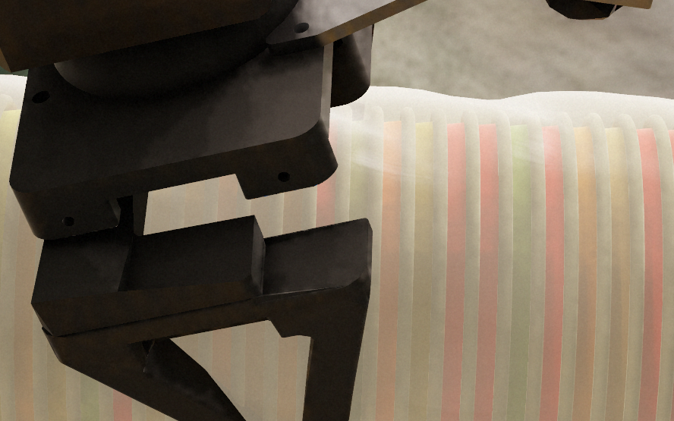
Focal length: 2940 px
The surface at x=76, y=38 appears at a camera distance of 57 centimeters.
Looking through the camera, the surface at x=299, y=31 is about 60 centimeters away.
Measured in 3D, the distance from the surface at x=209, y=159 to the surface at x=606, y=1 is 9 centimeters.
The 3D distance between the surface at x=187, y=420 and the surface at x=299, y=31 comes to 9 centimeters.
The distance between the lens and the surface at x=28, y=118 is 60 centimeters.
Measured from the camera, the surface at x=225, y=133 is 58 centimeters away.
Judging by eye, the surface at x=606, y=1 is 60 centimeters from the camera.
